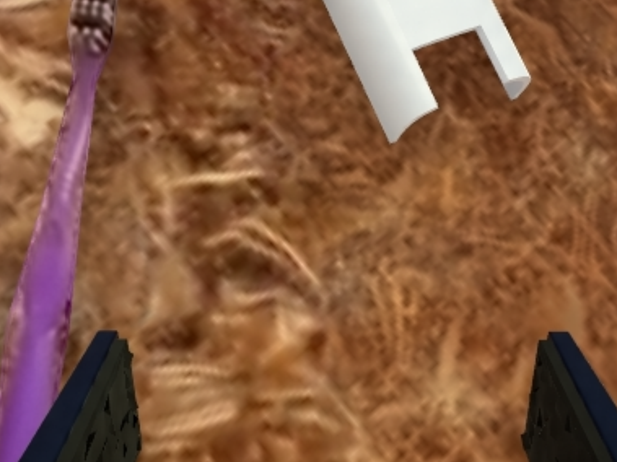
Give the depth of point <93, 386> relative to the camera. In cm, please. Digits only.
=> 11.9
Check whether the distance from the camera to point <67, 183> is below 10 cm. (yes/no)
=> no
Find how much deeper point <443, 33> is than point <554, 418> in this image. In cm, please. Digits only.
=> 7.9
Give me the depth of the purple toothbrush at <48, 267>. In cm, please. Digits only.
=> 18.5
